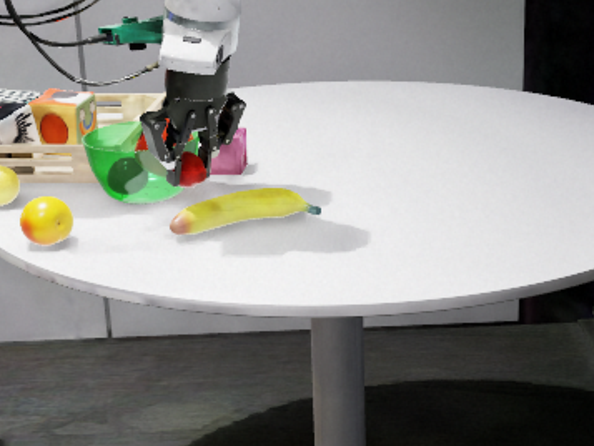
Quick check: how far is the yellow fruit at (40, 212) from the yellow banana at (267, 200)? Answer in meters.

0.3 m.

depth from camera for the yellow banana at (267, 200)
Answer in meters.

1.5 m.

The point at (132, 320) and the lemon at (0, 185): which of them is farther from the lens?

The point at (132, 320).

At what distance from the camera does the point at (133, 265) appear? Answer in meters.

1.4 m.

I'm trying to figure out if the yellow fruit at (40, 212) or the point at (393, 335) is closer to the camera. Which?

The yellow fruit at (40, 212).

